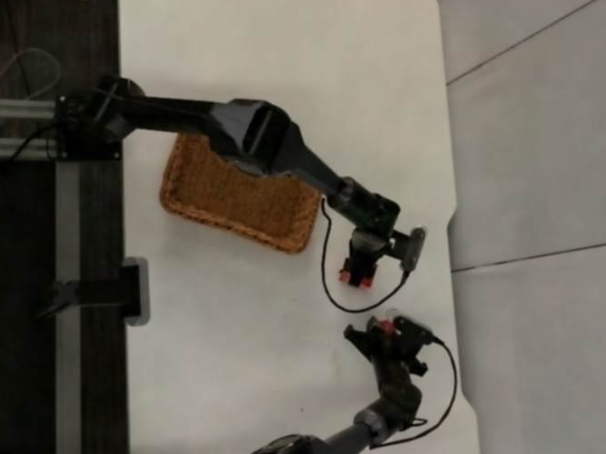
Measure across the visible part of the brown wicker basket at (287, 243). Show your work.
Real size ≈ 29.6 cm
Opposite edges: (165, 168), (316, 219)
Size in the image = √((316 - 165)² + (219 - 168)²) = 159 px
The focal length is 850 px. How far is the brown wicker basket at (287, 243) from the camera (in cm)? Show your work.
Depth = focal length · real size / size in the image = 850 · 29.6 / 159 = 158.2 cm
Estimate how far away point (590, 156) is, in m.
1.418
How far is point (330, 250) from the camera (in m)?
1.675
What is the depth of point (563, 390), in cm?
147.6
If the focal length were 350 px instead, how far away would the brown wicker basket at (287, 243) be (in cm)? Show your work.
Depth = focal length · real size / size in the image = 350 · 29.6 / 159 = 65.2 cm
